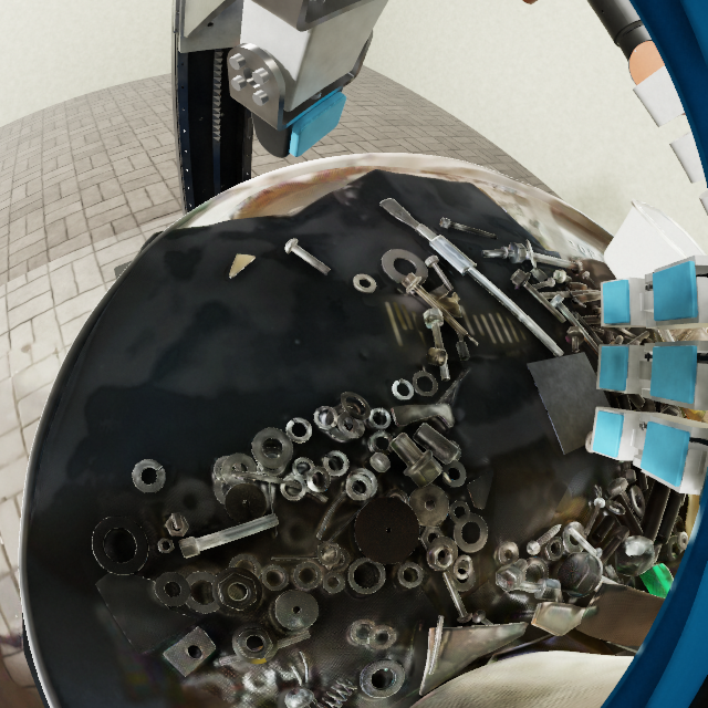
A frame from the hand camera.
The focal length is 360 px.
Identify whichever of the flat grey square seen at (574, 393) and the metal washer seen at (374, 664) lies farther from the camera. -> The more distant is the flat grey square.
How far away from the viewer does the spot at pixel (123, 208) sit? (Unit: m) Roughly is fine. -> Looks like 1.44 m.
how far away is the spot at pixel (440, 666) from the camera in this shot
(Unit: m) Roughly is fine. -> 0.09 m or so.
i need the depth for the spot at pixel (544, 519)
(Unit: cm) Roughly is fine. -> The depth is 15 cm.
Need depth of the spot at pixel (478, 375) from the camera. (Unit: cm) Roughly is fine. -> The depth is 18 cm.
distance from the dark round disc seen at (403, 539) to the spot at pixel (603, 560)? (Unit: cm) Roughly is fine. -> roughly 11 cm
